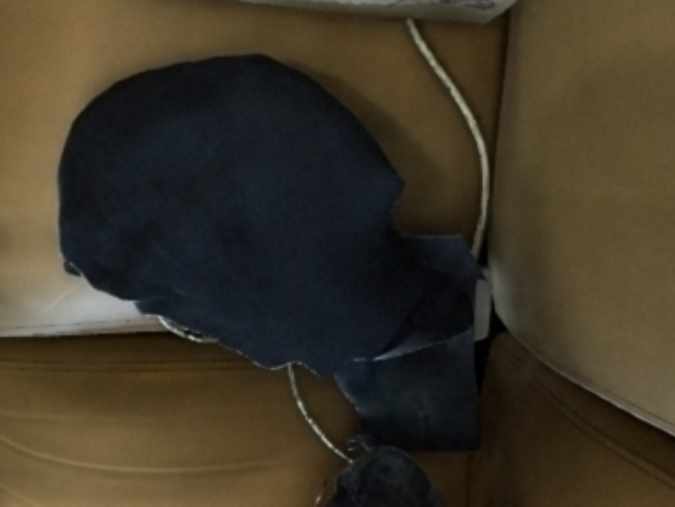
farther of the dark navy clothing at 260,165 and point 619,85 - the dark navy clothing at 260,165
closer one (point 277,385, point 181,133) - point 181,133
range point 406,332 to the dark navy clothing at 260,165 - 6.8 inches
Euclidean distance point 524,330 to point 361,406 - 6.5 inches
est. distance point 406,0 to point 619,85 - 6.8 inches
point 361,406 distance from lens - 22.7 inches
